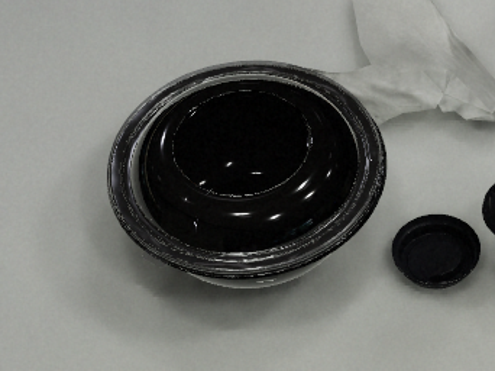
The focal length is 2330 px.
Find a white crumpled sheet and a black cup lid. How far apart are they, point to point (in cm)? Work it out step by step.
White crumpled sheet: at (416, 41), depth ≈ 232.3 cm
Black cup lid: at (423, 260), depth ≈ 218.0 cm
Difference across the image ≈ 20.7 cm
Depth difference = 232.3 - 218.0 = 14.3 cm
Distance = √(difference across the image² + depth difference²) = √(20.7² + 14.3²) = 25.2 cm
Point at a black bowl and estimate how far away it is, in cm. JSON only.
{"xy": [256, 281], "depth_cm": 208.6}
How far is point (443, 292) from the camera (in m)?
2.156
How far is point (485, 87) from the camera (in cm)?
228.2
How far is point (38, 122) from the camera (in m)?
2.321
